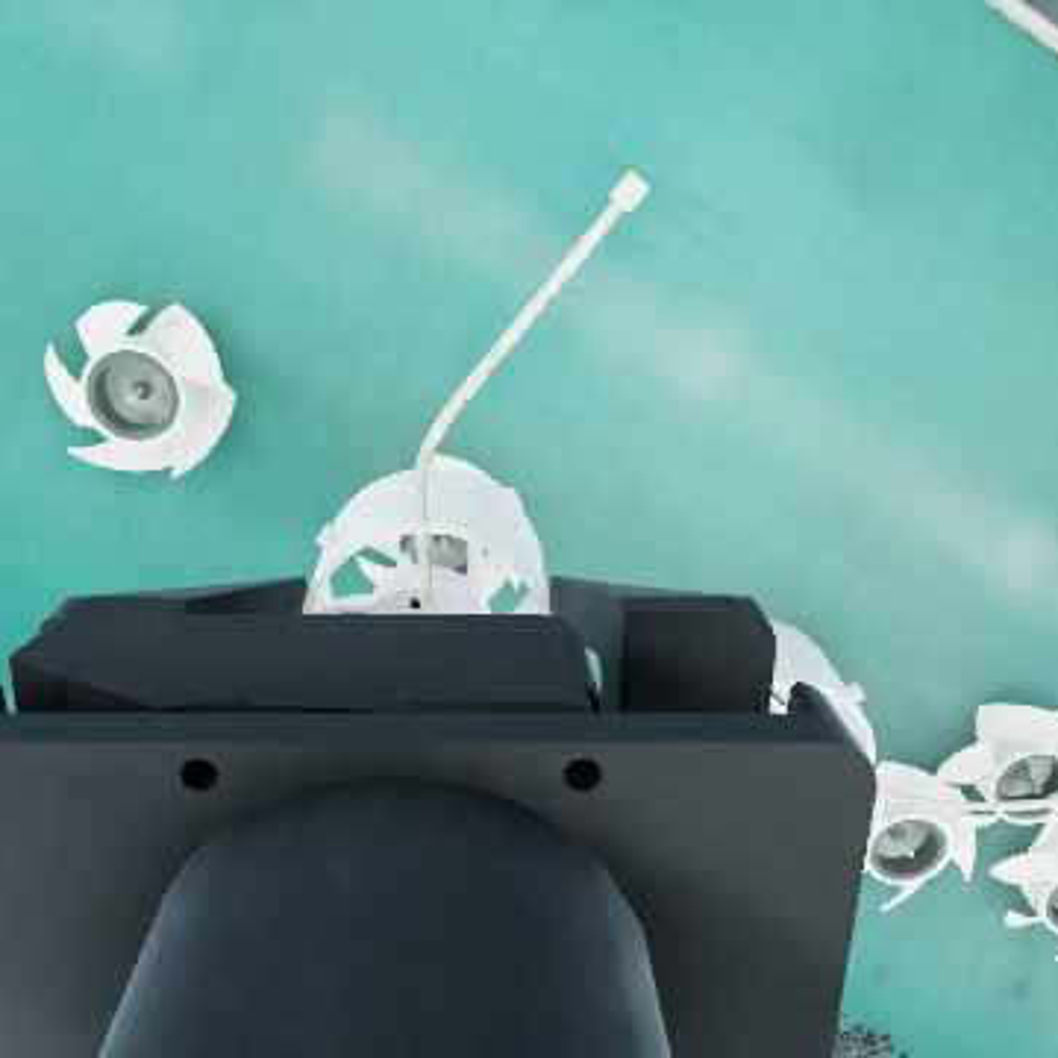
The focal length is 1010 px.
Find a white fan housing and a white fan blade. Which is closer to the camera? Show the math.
White fan housing: pixel (474, 506), depth ≈ 20.2 cm
White fan blade: pixel (171, 421), depth ≈ 24.5 cm
Comparison: 20.2 < 24.5
Answer: white fan housing
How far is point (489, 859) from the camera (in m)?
0.096
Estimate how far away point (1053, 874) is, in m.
0.296
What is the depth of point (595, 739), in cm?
10.4
